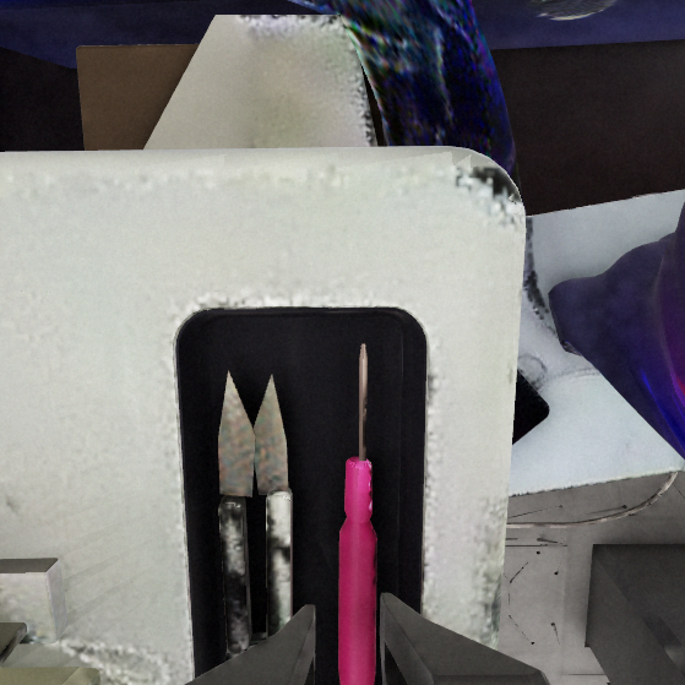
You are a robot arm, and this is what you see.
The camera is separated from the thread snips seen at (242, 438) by 19 cm.
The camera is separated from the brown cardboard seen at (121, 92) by 41 cm.
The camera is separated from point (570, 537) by 68 cm.
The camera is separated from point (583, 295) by 39 cm.
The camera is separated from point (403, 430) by 19 cm.
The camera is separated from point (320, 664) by 21 cm.
